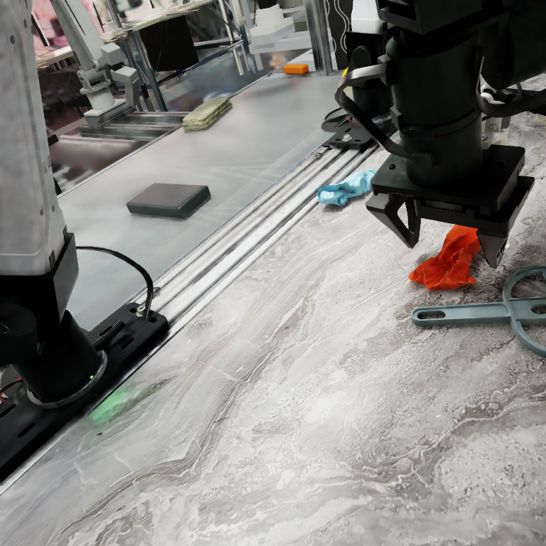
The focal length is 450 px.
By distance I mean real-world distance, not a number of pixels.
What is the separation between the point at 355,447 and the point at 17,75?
1.034 feet

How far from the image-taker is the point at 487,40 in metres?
0.296

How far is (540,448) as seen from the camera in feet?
0.921

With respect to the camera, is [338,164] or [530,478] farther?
[338,164]

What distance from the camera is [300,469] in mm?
309

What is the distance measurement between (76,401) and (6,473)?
72 mm

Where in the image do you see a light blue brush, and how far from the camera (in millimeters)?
(491, 311), 370 millimeters

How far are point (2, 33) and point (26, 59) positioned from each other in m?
0.023

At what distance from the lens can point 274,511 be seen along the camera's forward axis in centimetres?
29.1

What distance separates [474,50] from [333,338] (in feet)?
0.782

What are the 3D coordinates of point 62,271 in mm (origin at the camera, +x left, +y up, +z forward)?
(162, 1, 349)

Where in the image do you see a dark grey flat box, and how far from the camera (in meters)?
(159, 193), 0.693 meters

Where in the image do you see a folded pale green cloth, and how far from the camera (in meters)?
[189,124], 0.958 meters

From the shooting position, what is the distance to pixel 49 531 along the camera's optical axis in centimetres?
31.9

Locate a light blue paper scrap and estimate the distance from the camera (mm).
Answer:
[332,195], 561 mm

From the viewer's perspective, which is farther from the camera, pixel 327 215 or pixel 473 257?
pixel 327 215

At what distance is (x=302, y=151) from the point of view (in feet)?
2.410

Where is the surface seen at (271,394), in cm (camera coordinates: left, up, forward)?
(0.1, -9.8, 36.6)

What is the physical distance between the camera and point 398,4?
1.002 feet

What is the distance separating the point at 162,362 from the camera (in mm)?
429

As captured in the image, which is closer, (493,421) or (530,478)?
(530,478)
